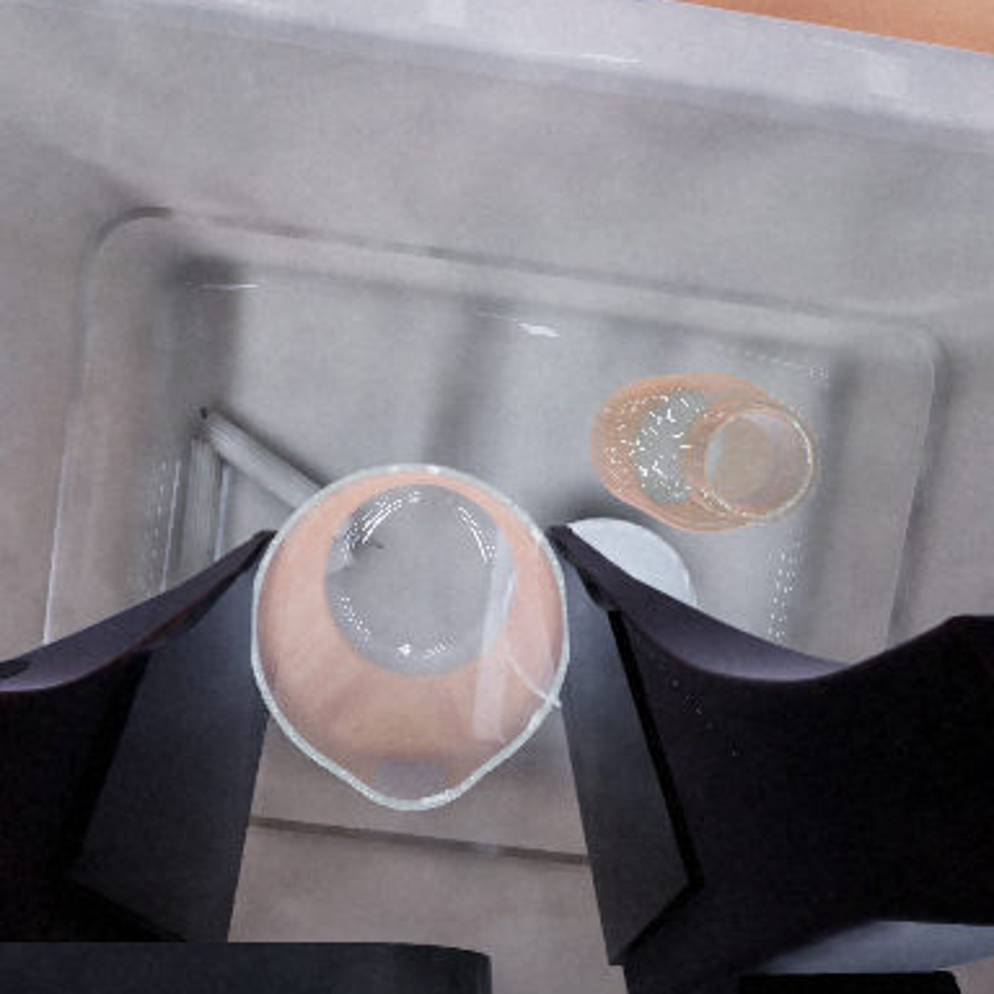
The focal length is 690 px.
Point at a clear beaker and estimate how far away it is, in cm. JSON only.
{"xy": [397, 692], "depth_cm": 16.4}
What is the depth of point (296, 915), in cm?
18.1
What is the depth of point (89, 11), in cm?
10.4
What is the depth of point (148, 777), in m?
0.080
